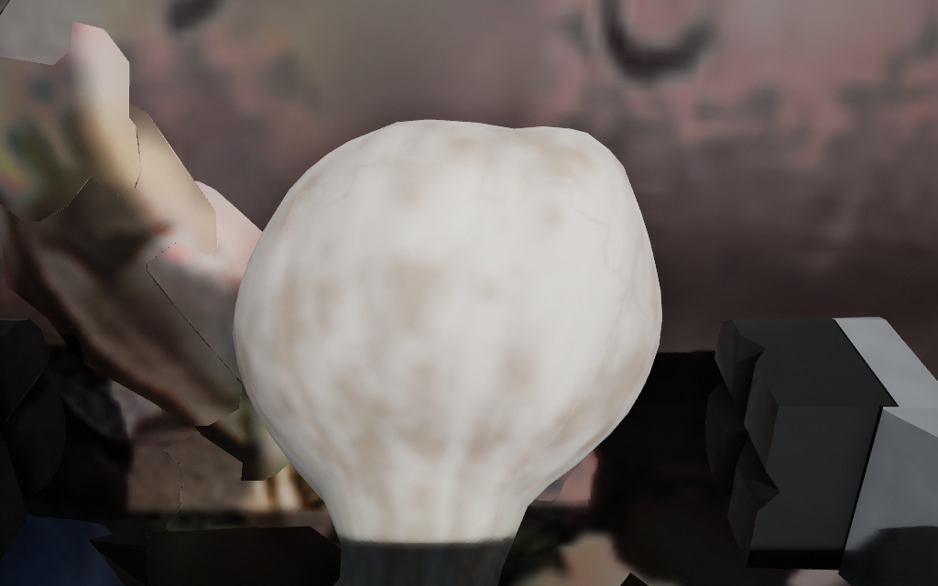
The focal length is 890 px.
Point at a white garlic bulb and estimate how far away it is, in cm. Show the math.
Pixel: (424, 426)
Edges: (235, 352), (656, 352)
Span in the image = 656 - 235 = 421 px
True span ≈ 4.1 cm
Distance = focal length × true span / span in the image = 890 × 4.1 / 421 = 8.7 cm
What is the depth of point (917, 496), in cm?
7.0
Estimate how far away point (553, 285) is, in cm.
7.5
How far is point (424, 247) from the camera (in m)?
0.073
